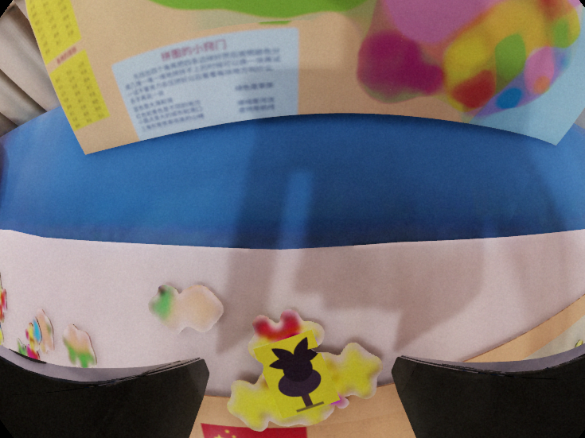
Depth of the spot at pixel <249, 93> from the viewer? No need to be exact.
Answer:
11 centimeters
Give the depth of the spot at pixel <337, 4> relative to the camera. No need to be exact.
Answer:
7 centimeters
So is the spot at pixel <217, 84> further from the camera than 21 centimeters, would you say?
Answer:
no
